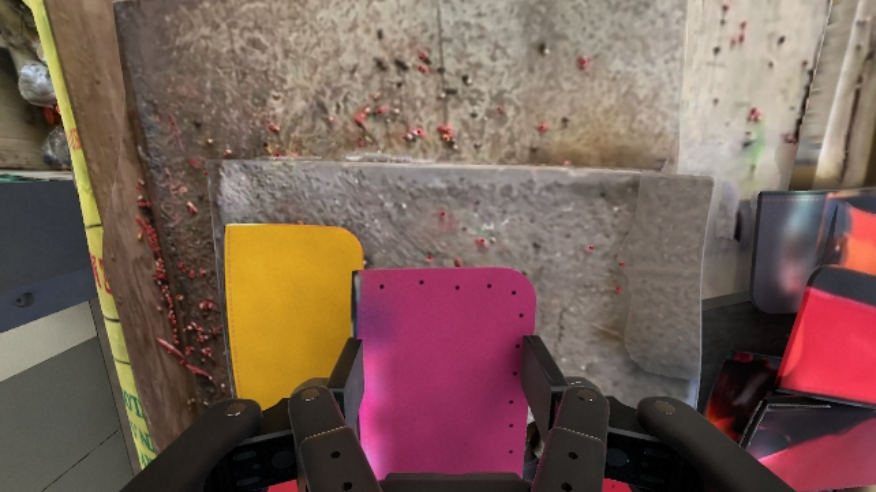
Operator: fingertips to the red black leather panel at (837, 357), forward component along the gripper's pointing direction only (metres)? Format: JSON
Robot: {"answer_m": 0.034}
Operator: State the lateral offset of the red black leather panel at (837, 357) with respect to the gripper tips. In metres, please. Format: JSON Count right as positive.
Robot: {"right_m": 0.204}
Operator: Homework: in the wrist camera image, how far above or below the gripper axis is the red black leather panel at (837, 357) (metres)? Format: JSON Count up as positive.
Robot: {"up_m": -0.022}
